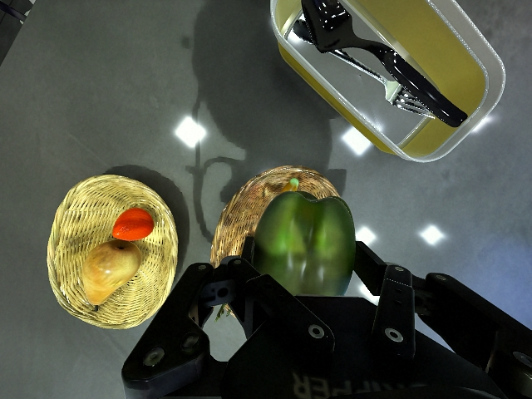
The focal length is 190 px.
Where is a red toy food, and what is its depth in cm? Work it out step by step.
Location: (129, 219)
Endpoints: (133, 207), (133, 240)
Size in pixels = 240 - 207 = 33 px
Physical size ≈ 4.4 cm
Depth = focal length × physical size / size in pixels = 190 × 4.4 / 33 = 25.3 cm
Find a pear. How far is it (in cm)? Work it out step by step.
Location: (111, 254)
Endpoints: (89, 251), (122, 285)
Size in pixels = √((122 - 89)² + (285 - 251)²) = 47 px
Physical size ≈ 6.1 cm
Depth = focal length × physical size / size in pixels = 190 × 6.1 / 47 = 24.7 cm
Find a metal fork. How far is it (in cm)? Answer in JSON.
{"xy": [392, 95], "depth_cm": 25.2}
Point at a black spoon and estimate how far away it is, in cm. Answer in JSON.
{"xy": [330, 21], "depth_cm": 23.1}
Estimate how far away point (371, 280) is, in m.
0.124
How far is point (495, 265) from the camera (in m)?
0.316
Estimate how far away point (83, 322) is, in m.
0.351
